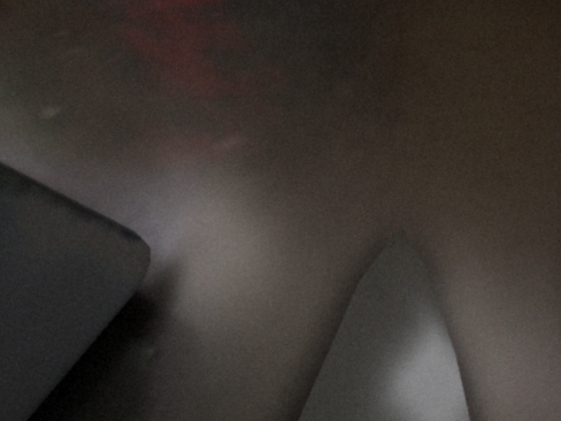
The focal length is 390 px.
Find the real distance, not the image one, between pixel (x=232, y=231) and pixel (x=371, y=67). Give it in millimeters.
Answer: 88mm
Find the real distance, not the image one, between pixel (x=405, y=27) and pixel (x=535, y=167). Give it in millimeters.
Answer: 93mm
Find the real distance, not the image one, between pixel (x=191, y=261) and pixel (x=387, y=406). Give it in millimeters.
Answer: 57mm
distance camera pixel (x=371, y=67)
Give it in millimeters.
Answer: 144mm
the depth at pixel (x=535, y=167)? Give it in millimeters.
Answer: 100mm
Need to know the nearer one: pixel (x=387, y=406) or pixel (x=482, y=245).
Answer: Pixel (x=387, y=406)
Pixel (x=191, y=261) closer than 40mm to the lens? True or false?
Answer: False
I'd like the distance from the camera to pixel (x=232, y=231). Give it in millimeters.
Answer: 103mm
